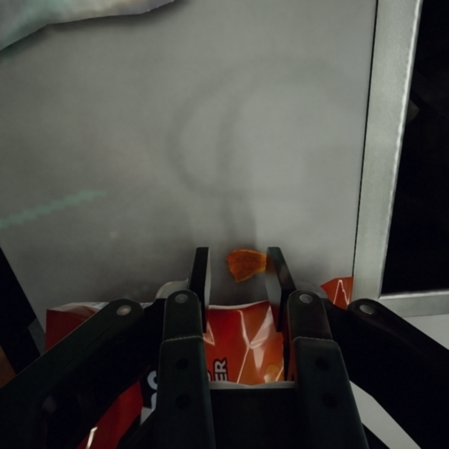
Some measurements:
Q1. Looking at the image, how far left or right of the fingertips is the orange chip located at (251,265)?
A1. 0.9 cm right

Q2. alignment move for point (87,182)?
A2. 7.8 cm left, then 3.9 cm up

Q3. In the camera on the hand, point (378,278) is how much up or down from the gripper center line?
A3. 1.9 cm down

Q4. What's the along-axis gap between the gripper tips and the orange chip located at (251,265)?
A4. 1.4 cm

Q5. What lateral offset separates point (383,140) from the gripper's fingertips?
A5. 6.9 cm right

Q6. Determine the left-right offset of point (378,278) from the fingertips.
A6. 8.5 cm right

